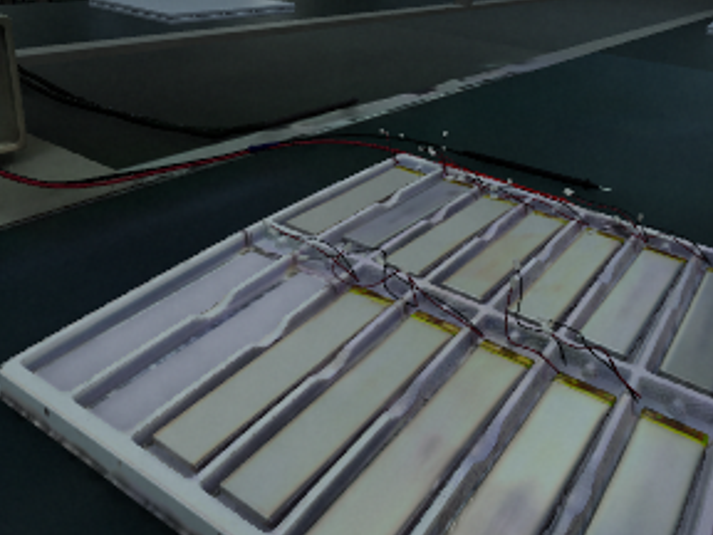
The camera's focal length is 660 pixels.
The white plastic cell tray located at (127,365) is at a depth of 10.5 in.
The real-world distance between the point at (372,221) and the white plastic cell tray located at (127,365) is approximately 6.8 in.
Out of the point at (461,375) and the point at (422,283), closest to the camera is the point at (461,375).
From the viewpoint of this photo, the point at (68,533) is 8.5 in away.
From the viewpoint of this photo, the point at (241,241) is 14.1 in away.
Of the point at (699,189) and the point at (144,87), the shallower in depth is the point at (699,189).
The picture puts the point at (372,221) at a depth of 15.3 in.
A straight line from the point at (68,533) to the point at (699,189) would be 20.6 in long.
